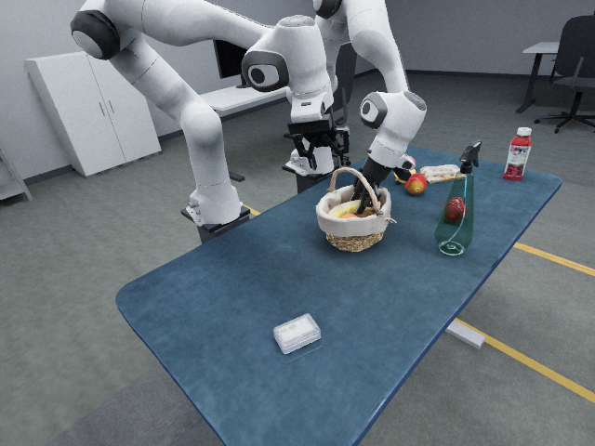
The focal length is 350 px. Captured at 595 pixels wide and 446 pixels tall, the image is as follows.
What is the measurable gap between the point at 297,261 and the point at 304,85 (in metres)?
0.478

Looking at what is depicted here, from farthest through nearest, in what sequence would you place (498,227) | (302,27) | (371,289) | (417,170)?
(417,170) > (498,227) > (371,289) > (302,27)

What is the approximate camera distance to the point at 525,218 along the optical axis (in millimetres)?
1066

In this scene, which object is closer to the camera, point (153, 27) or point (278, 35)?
point (278, 35)

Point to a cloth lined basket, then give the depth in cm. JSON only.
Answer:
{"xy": [367, 228], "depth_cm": 93.3}

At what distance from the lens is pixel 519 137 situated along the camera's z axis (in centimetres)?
121.5

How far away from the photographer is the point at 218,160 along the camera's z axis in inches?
42.76

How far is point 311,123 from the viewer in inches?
28.64

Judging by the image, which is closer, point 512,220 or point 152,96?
point 152,96

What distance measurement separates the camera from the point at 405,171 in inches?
37.16

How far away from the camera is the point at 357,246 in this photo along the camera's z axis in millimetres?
985

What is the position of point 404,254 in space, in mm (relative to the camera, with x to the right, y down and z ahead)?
(301, 87, 971)

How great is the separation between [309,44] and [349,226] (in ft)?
1.474

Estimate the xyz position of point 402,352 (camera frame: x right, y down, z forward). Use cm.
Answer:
(21.2, 26.3, 70.4)

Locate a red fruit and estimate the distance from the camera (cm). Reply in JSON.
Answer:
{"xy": [414, 184], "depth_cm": 121.5}

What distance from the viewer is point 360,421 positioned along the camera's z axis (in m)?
0.596

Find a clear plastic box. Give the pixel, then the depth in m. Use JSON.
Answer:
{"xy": [292, 339], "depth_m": 0.726}

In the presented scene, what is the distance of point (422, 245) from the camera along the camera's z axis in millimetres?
996

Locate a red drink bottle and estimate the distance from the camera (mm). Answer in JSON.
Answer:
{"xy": [520, 142], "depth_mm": 1209}

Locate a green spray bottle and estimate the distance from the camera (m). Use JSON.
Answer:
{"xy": [450, 242], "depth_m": 0.912}

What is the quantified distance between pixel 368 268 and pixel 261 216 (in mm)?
453

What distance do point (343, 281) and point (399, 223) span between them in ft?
1.070
